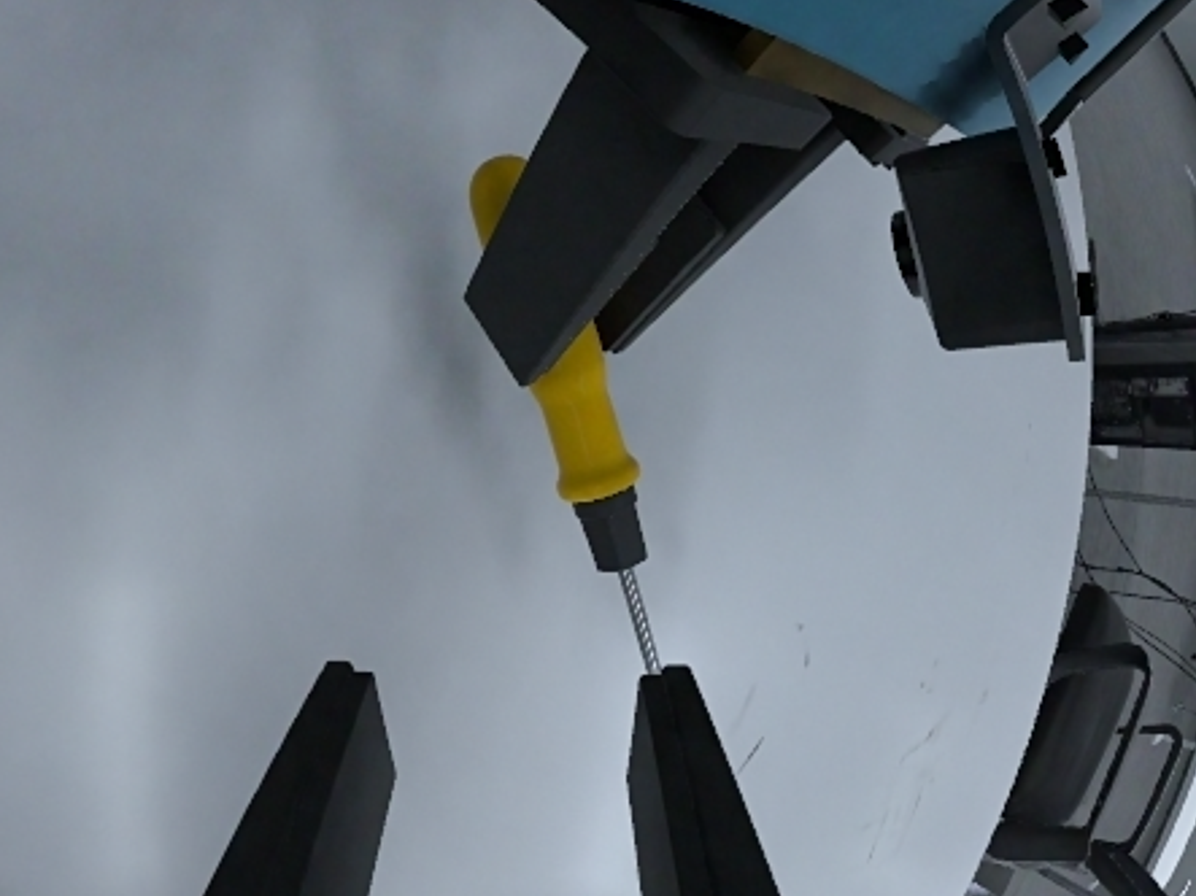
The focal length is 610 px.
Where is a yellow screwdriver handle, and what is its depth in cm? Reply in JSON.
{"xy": [581, 379], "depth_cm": 12.1}
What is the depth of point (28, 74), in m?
0.117
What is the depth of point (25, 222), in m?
0.127
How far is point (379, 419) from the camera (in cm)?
16.9
